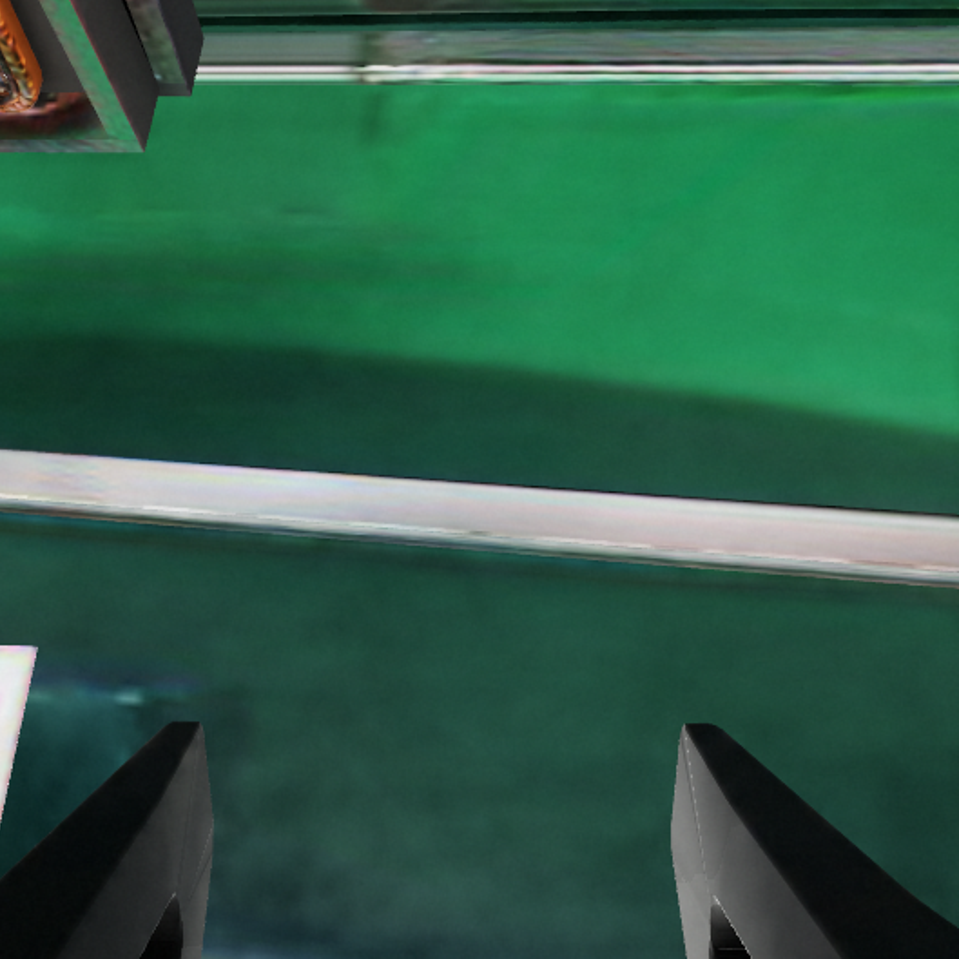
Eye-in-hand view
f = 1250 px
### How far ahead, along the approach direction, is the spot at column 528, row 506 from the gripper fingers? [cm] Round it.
34

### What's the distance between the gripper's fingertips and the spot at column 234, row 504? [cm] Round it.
40

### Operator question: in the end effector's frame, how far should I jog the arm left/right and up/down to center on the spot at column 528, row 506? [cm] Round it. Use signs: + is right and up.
(+4, -18)

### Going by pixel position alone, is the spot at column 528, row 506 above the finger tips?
yes

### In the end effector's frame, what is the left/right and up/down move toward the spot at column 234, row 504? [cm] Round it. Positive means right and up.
(-8, -19)

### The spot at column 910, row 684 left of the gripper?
no

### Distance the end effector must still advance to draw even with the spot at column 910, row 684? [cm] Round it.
31

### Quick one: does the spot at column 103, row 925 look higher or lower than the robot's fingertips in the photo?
lower

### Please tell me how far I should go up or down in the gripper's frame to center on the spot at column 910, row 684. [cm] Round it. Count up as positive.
-24

